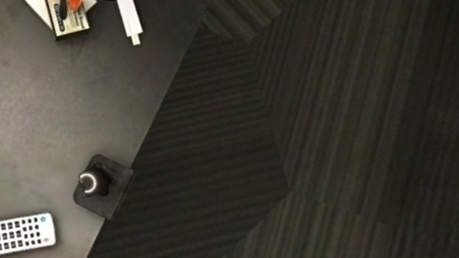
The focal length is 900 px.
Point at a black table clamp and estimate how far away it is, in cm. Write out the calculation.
Position in the image: (113, 182)
Endpoints: (89, 210), (114, 161)
Apparent size = sqrt((114 - 89)^2 + (210 - 161)^2) = 55 px
Physical size ≈ 7.8 cm
Depth = focal length * physical size / apparent size = 900 * 7.8 / 55 = 127.6 cm
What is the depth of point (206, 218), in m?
2.168
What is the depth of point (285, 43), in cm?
222.1
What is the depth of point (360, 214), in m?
2.192
